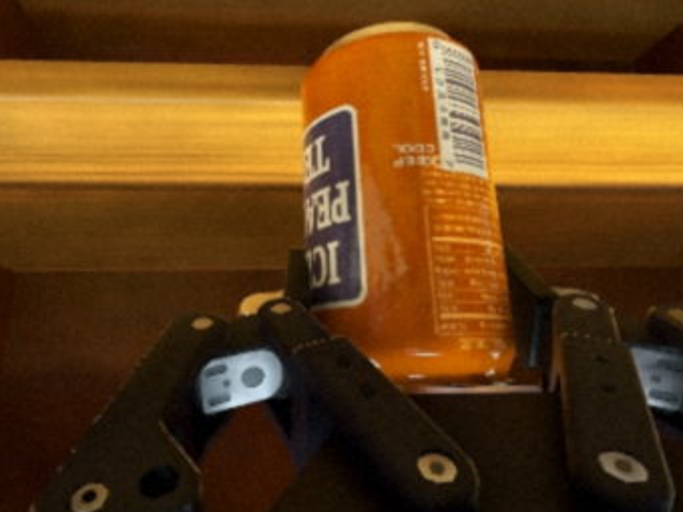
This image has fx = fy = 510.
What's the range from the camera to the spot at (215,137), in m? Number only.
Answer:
0.264
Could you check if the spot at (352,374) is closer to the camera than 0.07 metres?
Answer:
no
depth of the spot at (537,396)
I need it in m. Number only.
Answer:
0.102
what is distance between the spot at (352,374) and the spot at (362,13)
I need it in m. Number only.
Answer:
0.635
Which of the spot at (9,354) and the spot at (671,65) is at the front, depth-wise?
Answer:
spot at (9,354)
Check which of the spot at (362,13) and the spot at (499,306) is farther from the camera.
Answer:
spot at (362,13)
